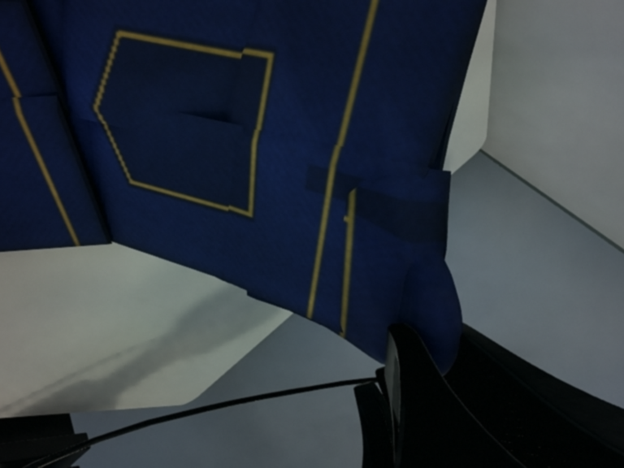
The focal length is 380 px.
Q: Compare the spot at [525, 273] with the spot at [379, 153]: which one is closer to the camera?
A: the spot at [379, 153]
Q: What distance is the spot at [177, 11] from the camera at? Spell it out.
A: thirteen centimetres
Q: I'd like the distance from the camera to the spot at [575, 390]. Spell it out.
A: eight centimetres
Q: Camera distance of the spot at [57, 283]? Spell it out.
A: twenty-seven centimetres
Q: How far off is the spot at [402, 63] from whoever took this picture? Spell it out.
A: eleven centimetres
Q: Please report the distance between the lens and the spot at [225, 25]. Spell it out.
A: thirteen centimetres
